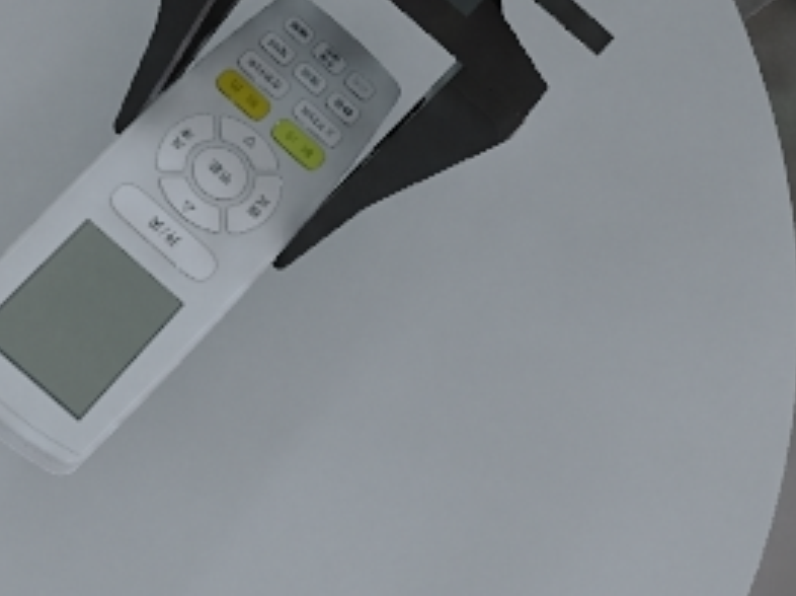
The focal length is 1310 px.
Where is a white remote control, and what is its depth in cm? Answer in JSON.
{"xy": [68, 308], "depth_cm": 31.7}
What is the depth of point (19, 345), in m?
0.31
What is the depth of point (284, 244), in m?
0.35
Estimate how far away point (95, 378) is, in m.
0.31
